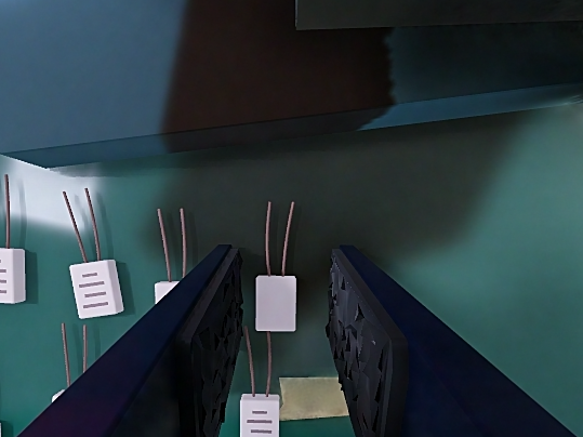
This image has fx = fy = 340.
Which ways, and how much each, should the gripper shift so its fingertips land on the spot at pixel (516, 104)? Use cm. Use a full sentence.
In gripper coordinates, the offset from the fingertips to the spot at pixel (516, 104) is 5.7 cm to the right, 4.8 cm up and 0.6 cm forward.
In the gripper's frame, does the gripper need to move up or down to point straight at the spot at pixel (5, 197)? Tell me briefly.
Go up.
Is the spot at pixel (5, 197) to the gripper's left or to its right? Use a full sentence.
Relative to my fingers, the spot at pixel (5, 197) is on my left.
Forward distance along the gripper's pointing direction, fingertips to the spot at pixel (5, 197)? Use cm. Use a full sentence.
The fingertips would come level with the spot at pixel (5, 197) after a forward move of 0.5 cm.
